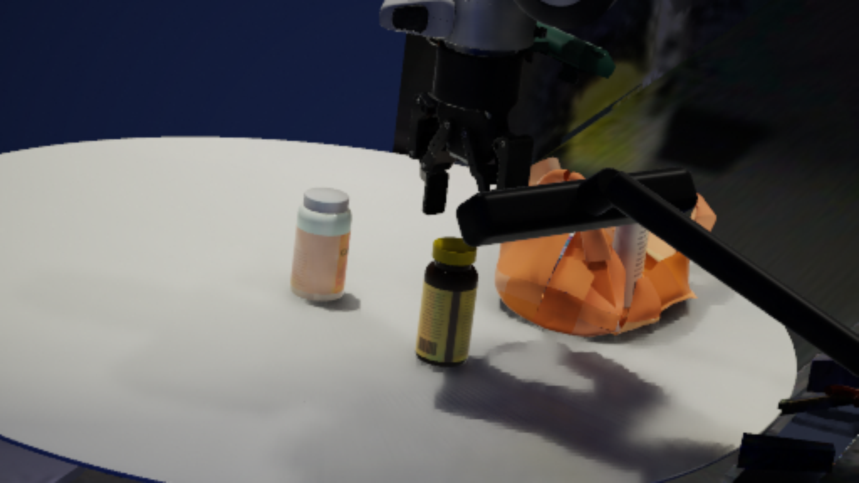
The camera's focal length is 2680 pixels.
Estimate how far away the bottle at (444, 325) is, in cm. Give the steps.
True size ≈ 9.3 cm
Edge pixels: (439, 367), (452, 265)
Size in the image = √((452 − 439)² + (367 − 265)²) = 103 px
Distance from the camera = focal length × true size / size in the image = 2680 × 9.3 / 103 = 242.0 cm
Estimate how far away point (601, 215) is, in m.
1.732
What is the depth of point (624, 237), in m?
2.523
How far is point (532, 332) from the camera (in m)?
2.472
